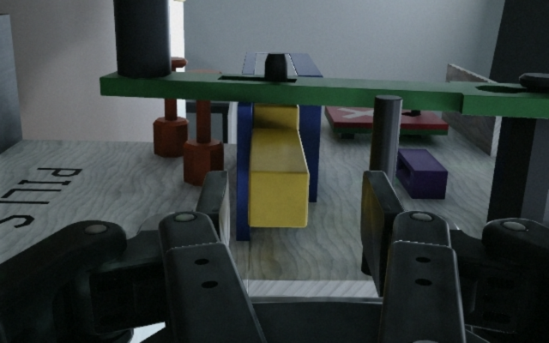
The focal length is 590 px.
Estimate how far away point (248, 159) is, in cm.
24.7
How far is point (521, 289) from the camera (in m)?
0.121
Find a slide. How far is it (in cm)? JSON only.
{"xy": [278, 146], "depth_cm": 22.3}
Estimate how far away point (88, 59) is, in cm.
61.0
